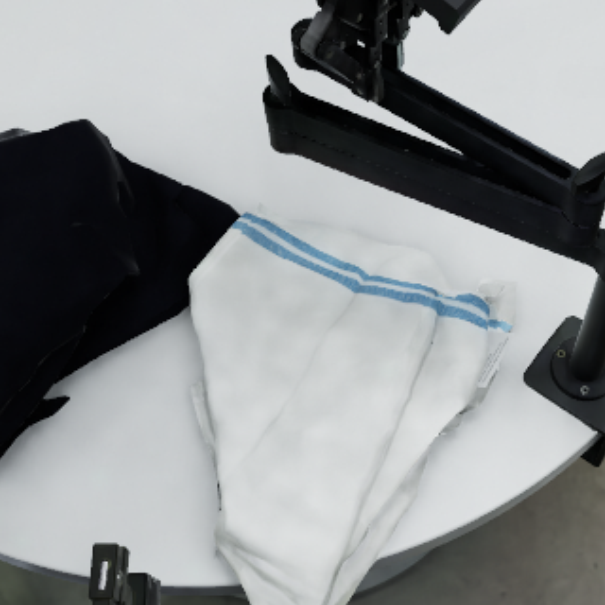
<question>The white towel at (399, 363) further away than the surface at (371, 201)?</question>
<answer>no</answer>
<question>Now determine: the surface at (430, 435) or the surface at (469, 25), which is farther from the camera?</question>
<answer>the surface at (469, 25)</answer>
<question>Is the surface at (331, 428) at less than 40cm from the camera?</question>
<answer>no</answer>
<question>Estimate how far from the lens the surface at (405, 307) is. Roughly is fine.</question>
<answer>approximately 81cm</answer>
